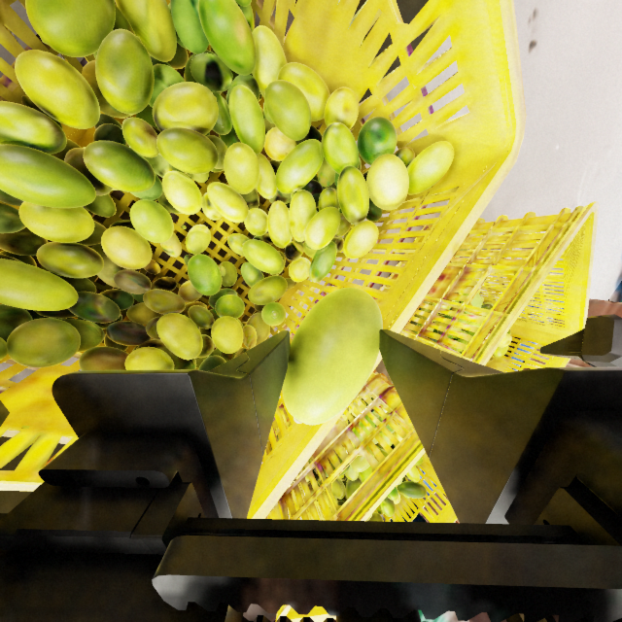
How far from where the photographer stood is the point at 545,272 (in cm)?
26.6

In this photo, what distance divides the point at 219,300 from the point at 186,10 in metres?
0.284

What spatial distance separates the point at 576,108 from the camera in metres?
0.641

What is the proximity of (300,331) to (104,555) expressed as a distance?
0.085 meters

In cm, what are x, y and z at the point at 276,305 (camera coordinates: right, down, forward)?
(-5.3, -0.8, 28.8)

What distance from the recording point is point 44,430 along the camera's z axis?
0.167 m

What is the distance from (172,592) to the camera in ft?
0.074

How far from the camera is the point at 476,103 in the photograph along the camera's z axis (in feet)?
0.545

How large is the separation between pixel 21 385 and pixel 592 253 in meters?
0.808

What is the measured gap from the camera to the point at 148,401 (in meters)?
0.037

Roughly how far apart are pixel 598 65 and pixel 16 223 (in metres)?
1.500

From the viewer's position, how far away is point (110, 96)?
160mm

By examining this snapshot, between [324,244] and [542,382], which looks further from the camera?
[324,244]

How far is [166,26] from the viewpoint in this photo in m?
0.177

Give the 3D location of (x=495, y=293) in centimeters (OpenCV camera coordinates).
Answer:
(54.9, -5.1, 56.0)

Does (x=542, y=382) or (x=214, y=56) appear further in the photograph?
(x=214, y=56)

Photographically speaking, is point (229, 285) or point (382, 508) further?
point (382, 508)
